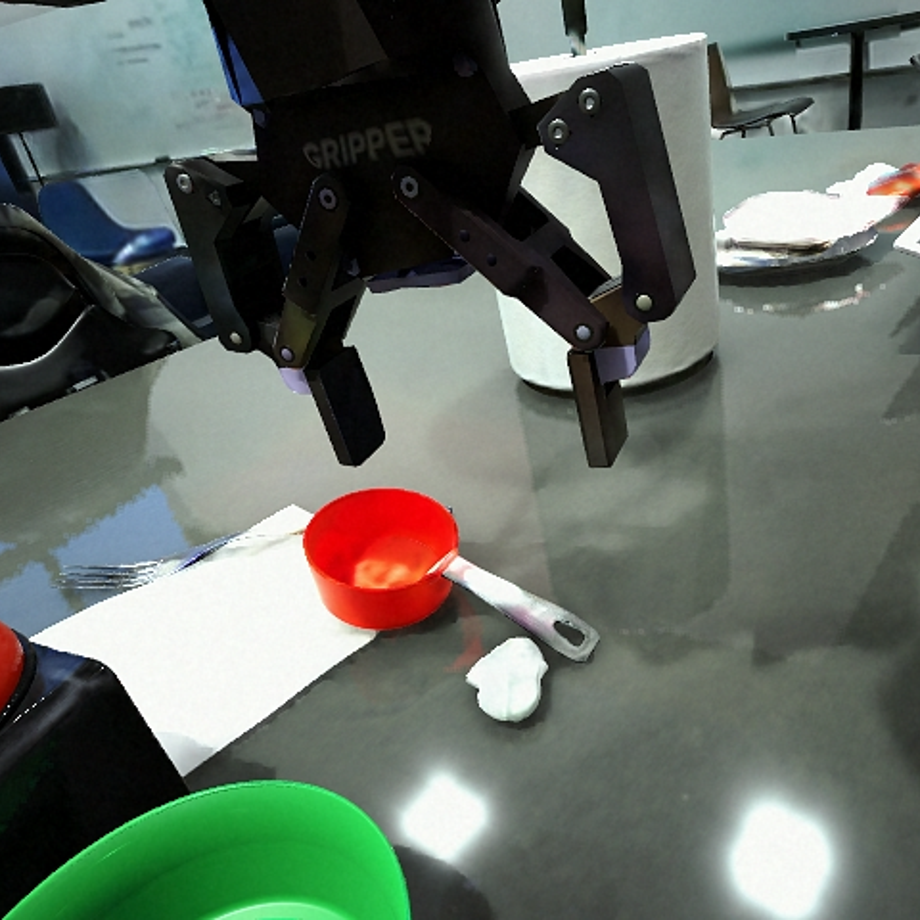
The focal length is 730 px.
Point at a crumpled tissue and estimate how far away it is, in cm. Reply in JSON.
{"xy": [497, 675], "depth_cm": 29.2}
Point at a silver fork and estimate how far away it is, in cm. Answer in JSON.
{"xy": [173, 568], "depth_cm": 41.8}
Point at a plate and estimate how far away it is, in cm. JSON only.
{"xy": [773, 250], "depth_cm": 71.3}
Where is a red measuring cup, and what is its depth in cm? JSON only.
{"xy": [399, 556], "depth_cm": 37.8}
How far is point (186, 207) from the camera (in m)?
0.215
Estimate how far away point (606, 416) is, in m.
0.211
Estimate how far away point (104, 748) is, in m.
0.233
